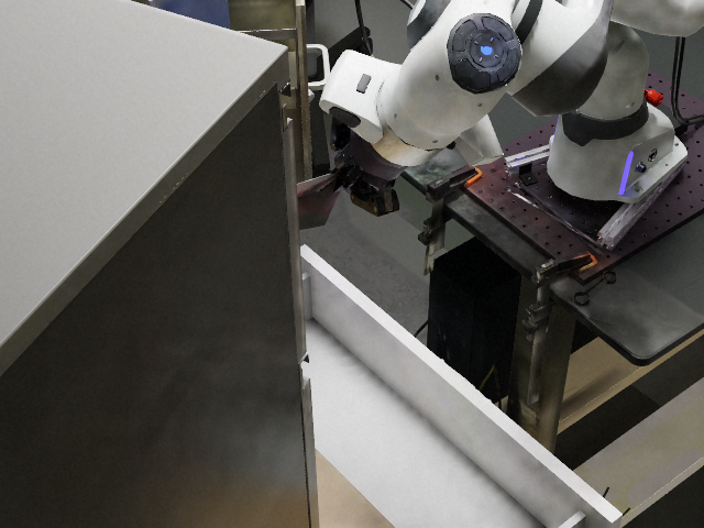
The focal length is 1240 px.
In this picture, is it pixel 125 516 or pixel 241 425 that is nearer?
pixel 125 516

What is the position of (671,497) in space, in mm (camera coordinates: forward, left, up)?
(2486, -642, -470)

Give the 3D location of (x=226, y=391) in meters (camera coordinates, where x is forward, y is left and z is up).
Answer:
(0.988, 0.101, -0.101)

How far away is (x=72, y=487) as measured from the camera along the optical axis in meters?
0.813

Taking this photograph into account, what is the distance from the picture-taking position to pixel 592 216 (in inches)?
74.13

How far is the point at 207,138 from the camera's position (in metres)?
0.827

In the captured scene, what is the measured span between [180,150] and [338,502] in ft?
2.339

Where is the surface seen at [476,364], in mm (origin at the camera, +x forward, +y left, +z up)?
(2353, -237, -191)

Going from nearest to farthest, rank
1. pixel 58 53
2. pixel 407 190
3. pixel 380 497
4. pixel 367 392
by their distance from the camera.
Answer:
pixel 58 53, pixel 380 497, pixel 367 392, pixel 407 190

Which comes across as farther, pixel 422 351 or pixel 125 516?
pixel 422 351

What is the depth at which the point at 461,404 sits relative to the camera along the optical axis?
62.52 inches

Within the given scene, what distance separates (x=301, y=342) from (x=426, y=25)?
1.002ft

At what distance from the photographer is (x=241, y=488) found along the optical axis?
1087mm

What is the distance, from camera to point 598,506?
57.09 inches

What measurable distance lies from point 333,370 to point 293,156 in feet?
2.708

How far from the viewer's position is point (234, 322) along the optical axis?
3.155ft

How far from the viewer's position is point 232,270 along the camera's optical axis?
3.043 feet

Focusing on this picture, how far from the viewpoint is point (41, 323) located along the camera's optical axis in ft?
2.359

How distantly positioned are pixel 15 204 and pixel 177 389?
204 mm

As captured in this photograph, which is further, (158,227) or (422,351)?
(422,351)

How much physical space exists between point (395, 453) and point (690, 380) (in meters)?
1.259

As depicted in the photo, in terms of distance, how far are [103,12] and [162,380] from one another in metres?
0.280

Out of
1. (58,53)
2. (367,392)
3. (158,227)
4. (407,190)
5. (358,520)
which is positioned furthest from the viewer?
(407,190)
